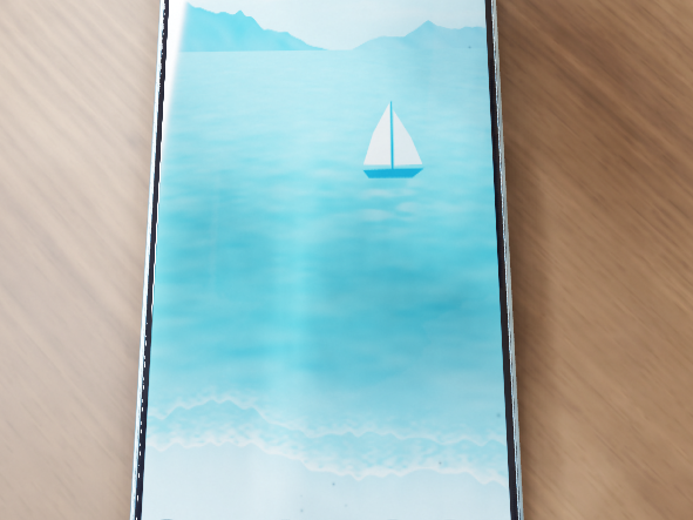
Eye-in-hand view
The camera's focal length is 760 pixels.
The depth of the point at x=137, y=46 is 16.8cm.
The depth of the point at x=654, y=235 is 15.8cm.
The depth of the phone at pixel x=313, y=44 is 15.9cm.
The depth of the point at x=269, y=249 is 14.7cm.
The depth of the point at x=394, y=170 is 15.1cm.
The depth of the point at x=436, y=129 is 15.3cm.
